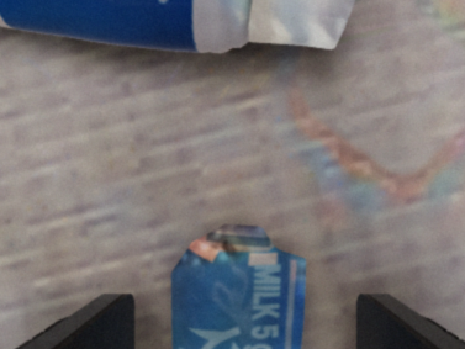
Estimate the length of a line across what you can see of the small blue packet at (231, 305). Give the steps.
Physical size ≈ 4.0 cm
Edge pixels: (171, 305), (304, 305)
Size in pixels = 304 - 171 = 133 px
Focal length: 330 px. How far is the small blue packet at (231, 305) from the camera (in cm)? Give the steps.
Depth = focal length * physical size / size in pixels = 330 * 4.0 / 133 = 9.9 cm
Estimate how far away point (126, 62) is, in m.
0.102
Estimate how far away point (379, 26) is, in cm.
10.1
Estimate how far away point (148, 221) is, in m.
0.101
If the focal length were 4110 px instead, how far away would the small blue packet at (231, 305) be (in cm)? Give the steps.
Depth = focal length * physical size / size in pixels = 4110 * 4.0 / 133 = 123.6 cm
